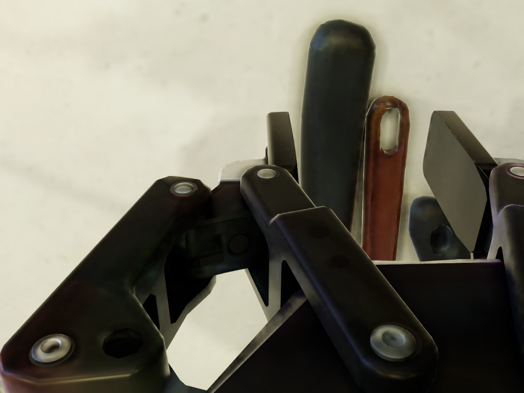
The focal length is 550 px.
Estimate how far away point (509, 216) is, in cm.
10.2
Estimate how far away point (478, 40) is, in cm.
24.1
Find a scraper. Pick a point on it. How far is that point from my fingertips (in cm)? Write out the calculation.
Where the fingertips would meet: at (356, 137), depth ≈ 17.1 cm
Scraper: at (387, 179), depth ≈ 27.0 cm
Ahead = object depth − fingertip depth = 27.0 − 17.1 = 9.9 cm
Right of the fingertips ≈ 3.3 cm
Down from the fingertips ≈ 1.0 cm
Distance = √(ahead² + right² + down²) = √(9.9² + 3.3² + 1.0²) = 10.5 cm
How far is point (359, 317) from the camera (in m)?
0.079
